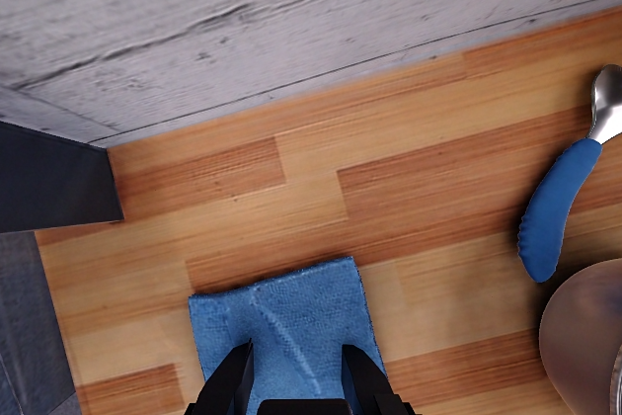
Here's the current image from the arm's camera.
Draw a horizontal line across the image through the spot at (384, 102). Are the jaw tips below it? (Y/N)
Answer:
Y
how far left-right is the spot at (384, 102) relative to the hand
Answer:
right: 2 inches
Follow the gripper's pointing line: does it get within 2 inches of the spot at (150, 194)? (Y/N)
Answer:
N
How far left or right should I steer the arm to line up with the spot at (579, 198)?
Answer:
right: 7 inches
